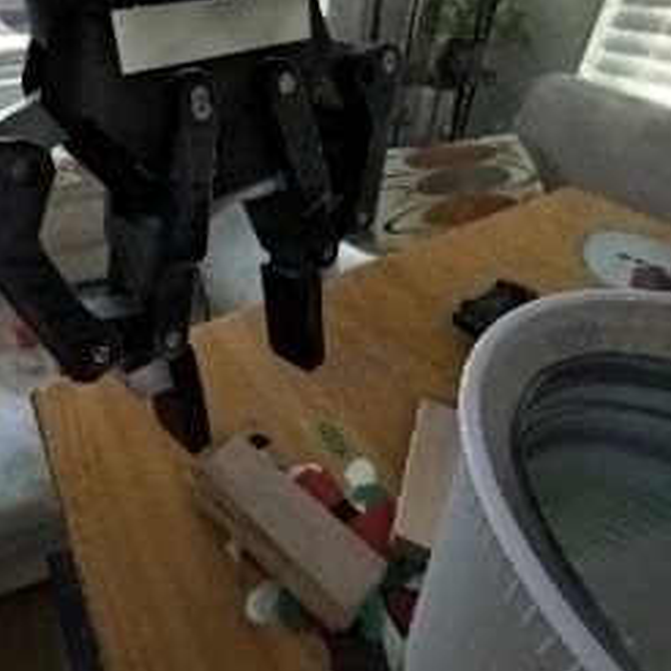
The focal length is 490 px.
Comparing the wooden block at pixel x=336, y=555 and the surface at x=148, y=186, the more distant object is the wooden block at pixel x=336, y=555.
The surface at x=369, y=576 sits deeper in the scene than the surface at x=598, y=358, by 4 cm.
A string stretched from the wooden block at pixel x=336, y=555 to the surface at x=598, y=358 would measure 11 cm.
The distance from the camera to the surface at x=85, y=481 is 23 cm.
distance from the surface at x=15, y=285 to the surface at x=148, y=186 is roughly 4 cm
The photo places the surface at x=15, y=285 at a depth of 8 cm.
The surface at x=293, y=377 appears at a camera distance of 30 cm.
